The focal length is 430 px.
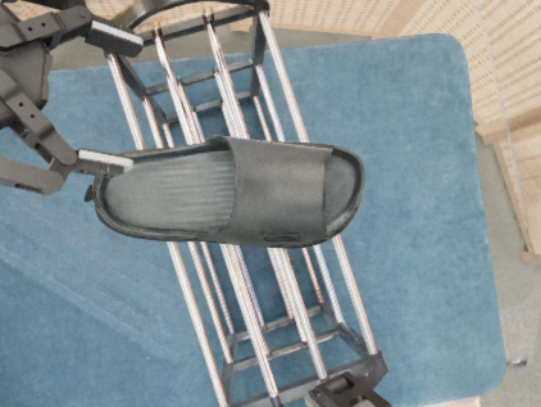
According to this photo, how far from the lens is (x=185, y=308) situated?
80.7 centimetres

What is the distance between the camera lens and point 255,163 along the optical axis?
15.82 inches

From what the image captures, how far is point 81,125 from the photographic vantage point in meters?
0.815

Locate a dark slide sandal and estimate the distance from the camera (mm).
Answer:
[241, 206], 402 mm

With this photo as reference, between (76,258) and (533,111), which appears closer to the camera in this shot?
(76,258)

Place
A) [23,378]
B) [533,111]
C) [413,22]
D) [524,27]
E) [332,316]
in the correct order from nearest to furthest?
[332,316] → [23,378] → [524,27] → [533,111] → [413,22]

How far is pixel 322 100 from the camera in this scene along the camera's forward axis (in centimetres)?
83.9

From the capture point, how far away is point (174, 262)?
46.8 centimetres

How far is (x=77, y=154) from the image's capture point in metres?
0.292

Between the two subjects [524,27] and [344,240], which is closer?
[344,240]

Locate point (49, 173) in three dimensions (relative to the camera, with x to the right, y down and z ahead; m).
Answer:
(-0.140, -0.019, 0.276)

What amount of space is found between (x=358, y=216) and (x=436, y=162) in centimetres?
18.6

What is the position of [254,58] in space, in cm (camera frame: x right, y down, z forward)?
(-2.3, -20.5, 62.0)

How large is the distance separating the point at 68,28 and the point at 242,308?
0.302 metres

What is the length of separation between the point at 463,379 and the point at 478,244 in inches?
10.27

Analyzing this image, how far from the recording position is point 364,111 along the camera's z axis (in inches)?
33.15

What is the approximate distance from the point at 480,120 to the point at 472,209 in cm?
81.9

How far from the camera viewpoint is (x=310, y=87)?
2.754 feet
